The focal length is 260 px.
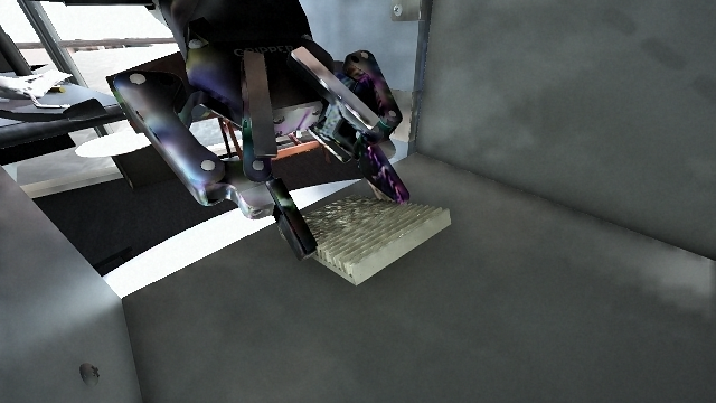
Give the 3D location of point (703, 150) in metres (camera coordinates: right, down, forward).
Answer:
(0.169, -0.025, 0.127)

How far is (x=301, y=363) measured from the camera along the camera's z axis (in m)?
0.100

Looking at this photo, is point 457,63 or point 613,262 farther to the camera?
point 457,63

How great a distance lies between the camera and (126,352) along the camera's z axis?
0.329 ft

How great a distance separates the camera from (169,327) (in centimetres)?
11.2

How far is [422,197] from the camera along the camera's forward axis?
191mm

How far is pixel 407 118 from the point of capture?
234mm

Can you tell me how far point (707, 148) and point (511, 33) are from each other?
4.50 inches

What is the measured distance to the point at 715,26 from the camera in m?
0.111

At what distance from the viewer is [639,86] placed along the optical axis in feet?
0.437

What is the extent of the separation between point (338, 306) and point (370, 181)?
0.075 meters

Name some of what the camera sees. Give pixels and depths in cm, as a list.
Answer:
- ridged rectangular block (359, 235): 11.5 cm

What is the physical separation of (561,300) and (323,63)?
6.98 inches

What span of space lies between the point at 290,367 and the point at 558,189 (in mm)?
196

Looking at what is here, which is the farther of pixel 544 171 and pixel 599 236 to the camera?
pixel 544 171

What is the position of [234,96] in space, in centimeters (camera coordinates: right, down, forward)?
(-6.0, -5.1, 12.6)

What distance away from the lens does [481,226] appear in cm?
16.3

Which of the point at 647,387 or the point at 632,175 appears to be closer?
the point at 647,387
